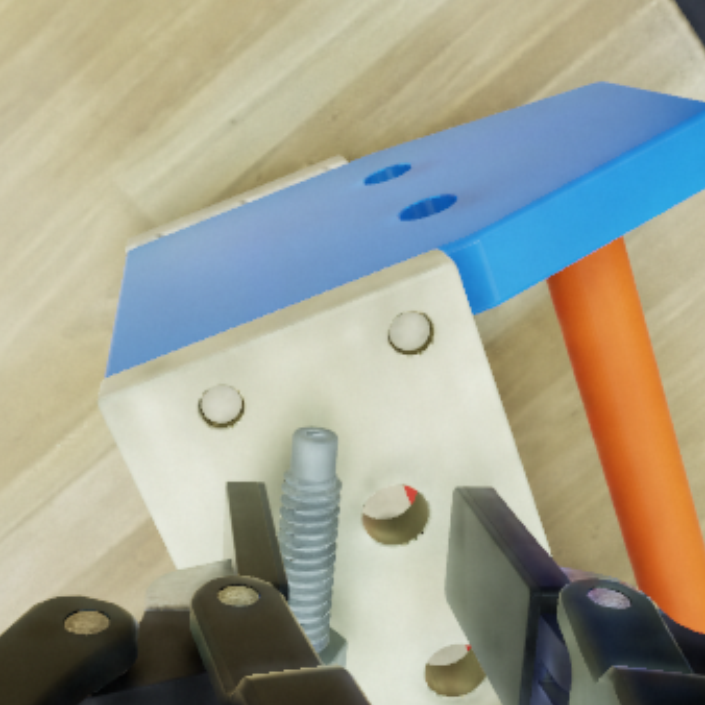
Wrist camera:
Does the camera see the surface at x=101, y=489 at a greater distance than the surface at x=272, y=553? Reply YES or NO.
YES
Distance from camera to the surface at x=324, y=157: does it exceed 440 millimetres? Reply YES or NO.
NO
Which sits in front relative to the camera, the surface at x=445, y=658 or the surface at x=259, y=399?
The surface at x=259, y=399
Work out how far the surface at x=568, y=505 is from the camera's viewpoint. I need it in mm.
342 millimetres
How far does the surface at x=482, y=564 lie from the point of view of this shot in mm?
152 millimetres
